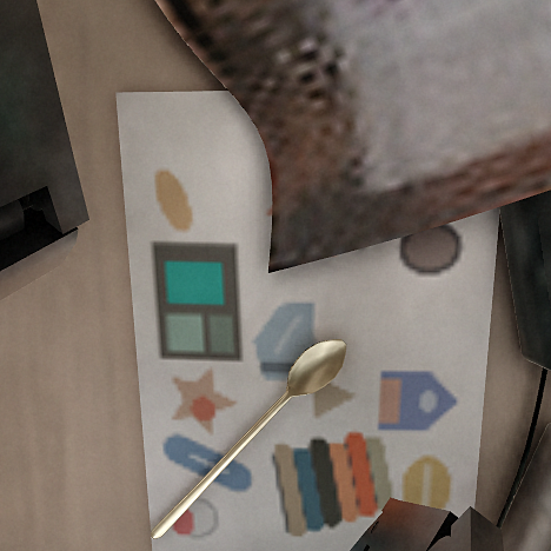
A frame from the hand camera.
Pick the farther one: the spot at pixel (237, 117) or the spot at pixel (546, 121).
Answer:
spot at pixel (237, 117)
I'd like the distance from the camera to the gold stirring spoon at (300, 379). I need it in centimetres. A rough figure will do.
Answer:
20
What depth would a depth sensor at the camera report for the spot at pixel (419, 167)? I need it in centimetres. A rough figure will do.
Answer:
17
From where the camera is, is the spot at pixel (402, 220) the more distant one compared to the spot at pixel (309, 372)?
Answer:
Nope.
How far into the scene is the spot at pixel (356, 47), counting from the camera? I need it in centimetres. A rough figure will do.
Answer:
18
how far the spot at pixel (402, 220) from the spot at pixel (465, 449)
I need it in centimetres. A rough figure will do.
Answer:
12
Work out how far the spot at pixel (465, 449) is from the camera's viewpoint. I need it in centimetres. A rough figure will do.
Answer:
20
